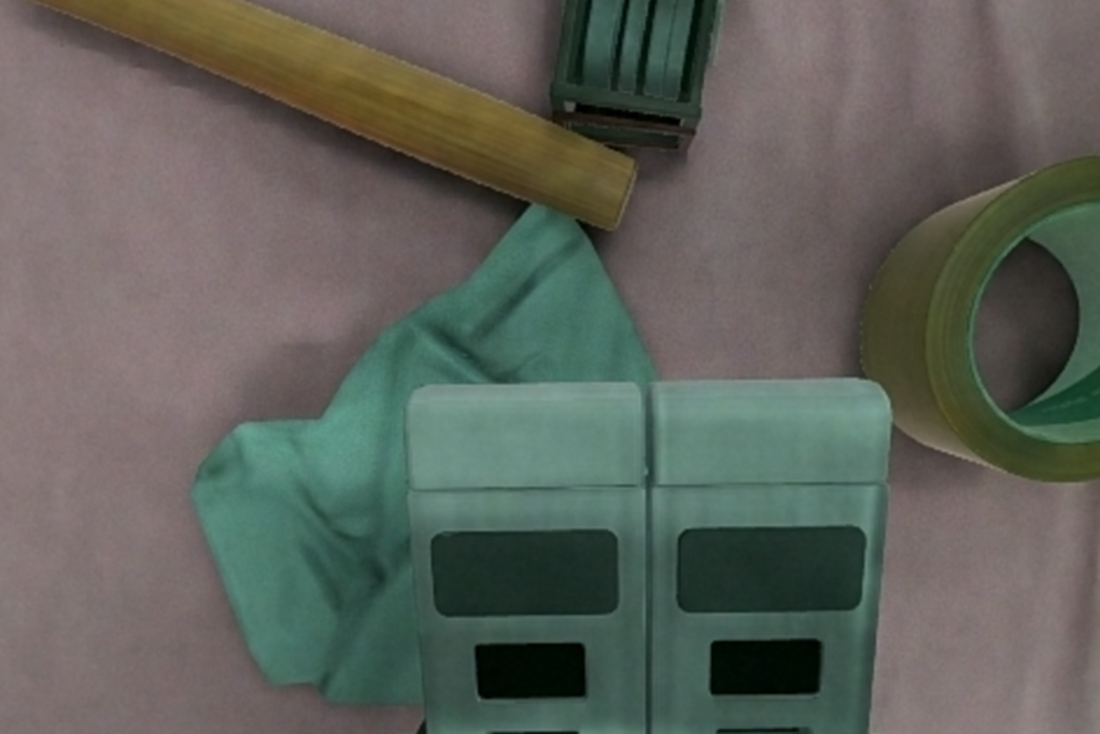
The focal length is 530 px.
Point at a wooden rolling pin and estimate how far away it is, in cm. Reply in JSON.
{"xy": [173, 22], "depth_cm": 18.4}
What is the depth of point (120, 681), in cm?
25.5
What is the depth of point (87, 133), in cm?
21.4
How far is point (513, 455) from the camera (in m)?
0.066
